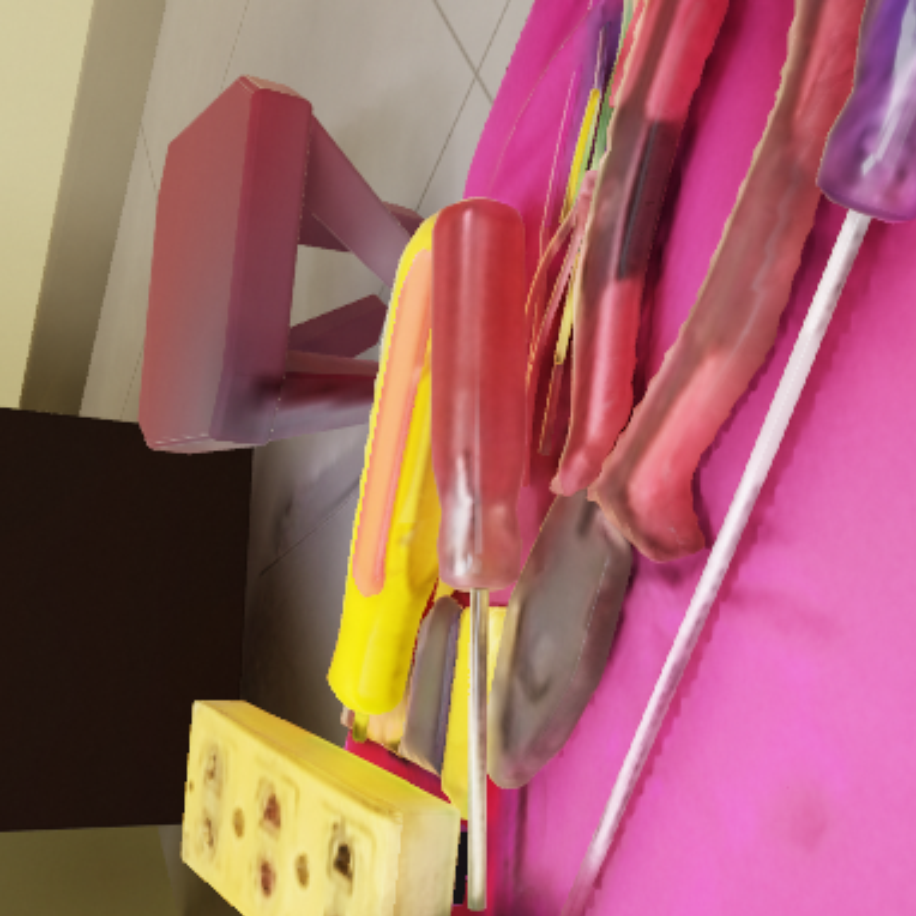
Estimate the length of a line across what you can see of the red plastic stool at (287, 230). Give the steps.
Physical size: about 24.0 cm
Opposite edges: (269, 440), (300, 96)
Apparent size = sqrt((300 - 269)^2 + (440 - 96)^2) = 345 px
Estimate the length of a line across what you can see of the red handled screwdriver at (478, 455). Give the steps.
Physical size: about 13.5 cm
Opposite edges: (478, 196), (478, 910)
Apparent size = 910 - 196 = 714 px
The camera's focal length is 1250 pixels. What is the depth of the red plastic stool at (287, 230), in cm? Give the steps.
Distance = focal length * physical size / apparent size = 1250 * 24.0 / 345 = 87.0 cm
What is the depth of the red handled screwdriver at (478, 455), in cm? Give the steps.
Distance = focal length * physical size / apparent size = 1250 * 13.5 / 714 = 23.6 cm
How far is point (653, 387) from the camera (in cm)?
21.4
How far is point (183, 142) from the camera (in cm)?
101.0
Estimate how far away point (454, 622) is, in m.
0.271
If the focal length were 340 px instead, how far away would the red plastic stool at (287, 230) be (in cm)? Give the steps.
Distance = focal length * physical size / apparent size = 340 * 24.0 / 345 = 23.7 cm
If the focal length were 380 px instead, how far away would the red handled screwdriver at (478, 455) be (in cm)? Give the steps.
Distance = focal length * physical size / apparent size = 380 * 13.5 / 714 = 7.2 cm
